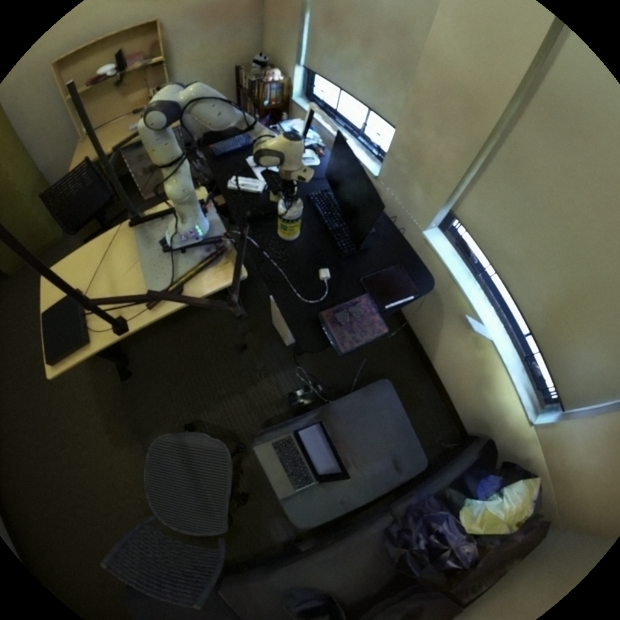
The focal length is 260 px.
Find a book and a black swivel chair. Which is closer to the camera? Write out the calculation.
Book: pixel (369, 324), depth ≈ 108.4 cm
Black swivel chair: pixel (102, 192), depth ≈ 143.4 cm
Depths: 108.4 < 143.4
Answer: book
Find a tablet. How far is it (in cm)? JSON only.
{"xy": [384, 287], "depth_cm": 120.4}
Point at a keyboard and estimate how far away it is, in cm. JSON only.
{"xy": [232, 147], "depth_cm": 147.7}
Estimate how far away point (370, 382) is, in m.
1.77
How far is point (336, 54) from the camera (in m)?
1.19
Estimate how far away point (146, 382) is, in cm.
158.3
